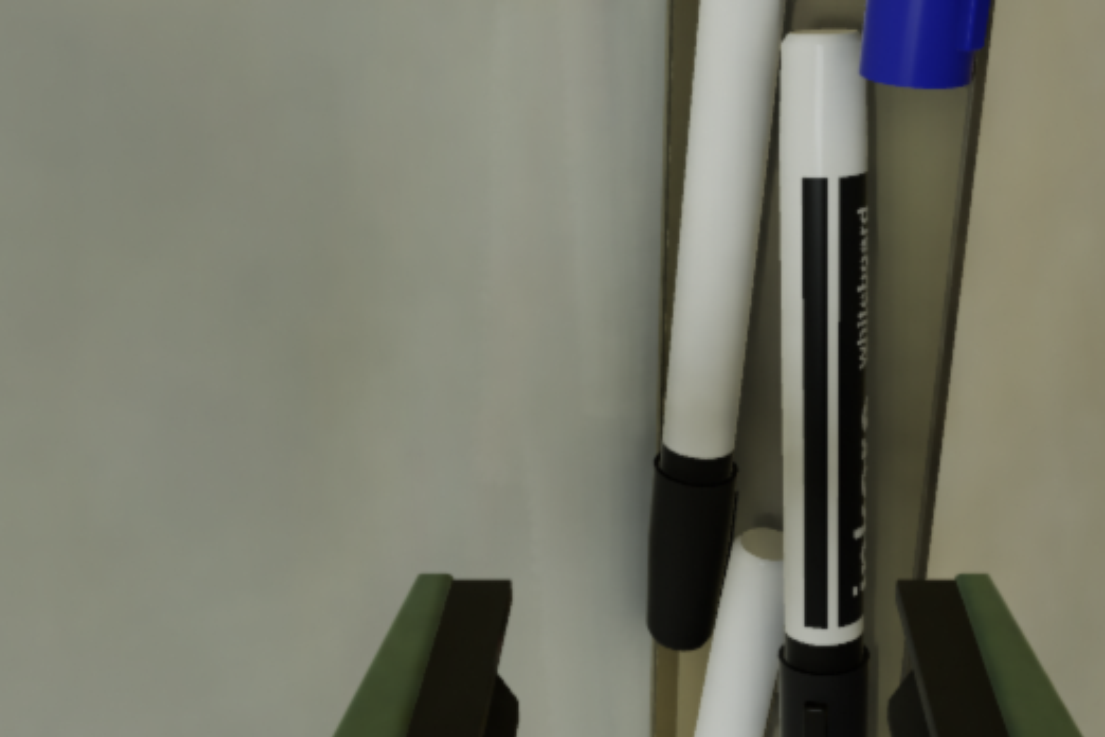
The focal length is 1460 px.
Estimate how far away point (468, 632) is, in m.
0.17
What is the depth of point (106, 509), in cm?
19.1
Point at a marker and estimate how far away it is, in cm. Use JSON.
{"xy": [826, 183], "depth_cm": 21.3}
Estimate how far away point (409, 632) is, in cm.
17.3
